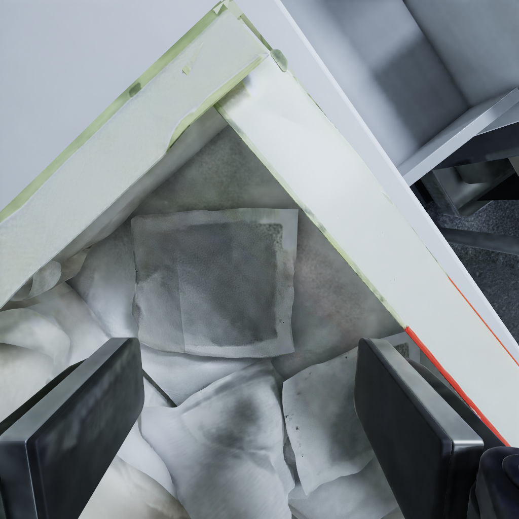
Prompt: Should the TCP slide left or right to align with the tea bag at (x=221, y=297)?
Response: left

Prompt: Q: how far are the fingertips from the spot at (x=65, y=352) in centimeters? Just the number.
Response: 7.4

Prompt: How far in the gripper's pointing direction does the tea bag at (x=221, y=297) lie beyond the fingertips in centimeters? Just the number.
Response: 4.0

Prompt: sideways offset the spot at (x=293, y=42) vs gripper
In centimeters, please. Just the number. Positive means right.
Response: 2.4

Prompt: Should the end effector go left or right so it's aligned with the spot at (x=0, y=28)?
Response: left

Prompt: Compute the distance along the gripper's forward axis from the finger tips to the spot at (x=0, y=28). In centimeters, please. Just the number.
Response: 11.7

Prompt: tcp to the spot at (x=293, y=42) along the approach axis, how far
In centimeters, please. Just the number.
Response: 12.0

